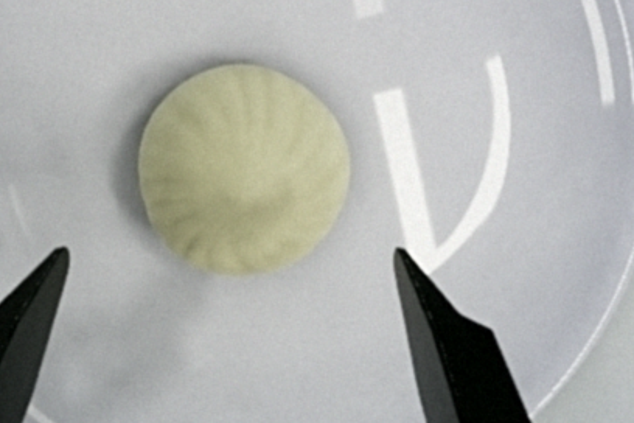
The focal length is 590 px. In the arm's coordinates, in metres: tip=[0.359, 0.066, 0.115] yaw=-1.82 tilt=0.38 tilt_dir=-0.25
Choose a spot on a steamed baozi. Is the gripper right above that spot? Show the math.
Steamed baozi: at (268, 156)
Where the gripper would land: (235, 213)
Error right in the picture: about 0.010 m
Error up in the picture: about 0.018 m
Picture right, in the arm's axes = (cos(yaw), sin(yaw)) = (cos(-1.82), sin(-1.82)) = (-0.247, -0.969)
Picture up, in the arm's axes = (-sin(yaw), cos(yaw)) = (0.969, -0.247)
Move = error right * picture right + error up * picture up = 0.010 * (-0.247, -0.969) + 0.018 * (0.969, -0.247) = (0.015, -0.014) m
Goal = tip + move = (0.359, 0.066) + (0.015, -0.014) = (0.374, 0.052) m
Distance to move = sqrt(0.015^2 + (-0.014)^2) = 0.021 m
Lined up (within 0.02 m)? 0.021 >= 0.02, so no
